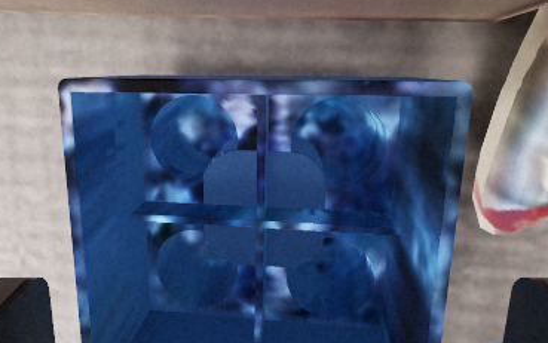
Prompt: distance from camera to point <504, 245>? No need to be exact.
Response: It's about 12 centimetres away.

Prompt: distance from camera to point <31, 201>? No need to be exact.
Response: It's about 12 centimetres away.

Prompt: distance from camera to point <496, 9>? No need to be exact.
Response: It's about 9 centimetres away.

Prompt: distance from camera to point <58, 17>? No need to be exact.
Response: It's about 11 centimetres away.

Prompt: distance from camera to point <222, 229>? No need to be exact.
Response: It's about 10 centimetres away.

